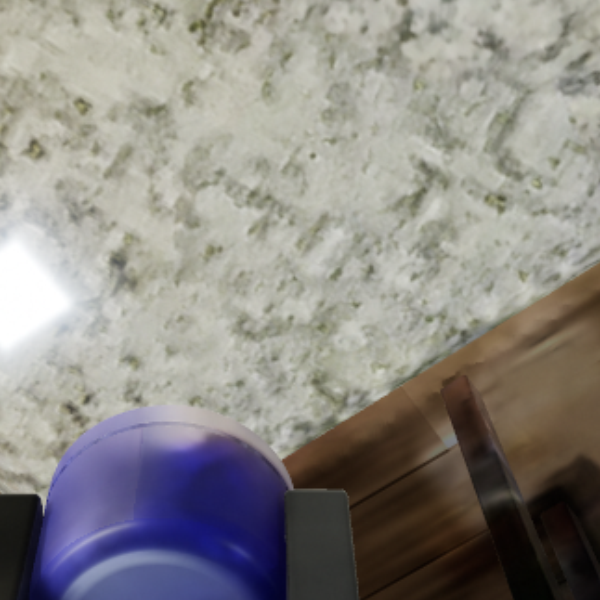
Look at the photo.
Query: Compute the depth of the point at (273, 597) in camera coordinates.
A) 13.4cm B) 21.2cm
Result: A)
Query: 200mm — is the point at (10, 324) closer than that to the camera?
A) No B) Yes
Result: A)
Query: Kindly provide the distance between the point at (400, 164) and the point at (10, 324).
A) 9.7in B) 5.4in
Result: B)
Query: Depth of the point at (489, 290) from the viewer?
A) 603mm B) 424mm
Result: B)
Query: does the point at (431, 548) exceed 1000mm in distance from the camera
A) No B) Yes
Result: B)
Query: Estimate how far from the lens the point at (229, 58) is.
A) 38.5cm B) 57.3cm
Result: A)
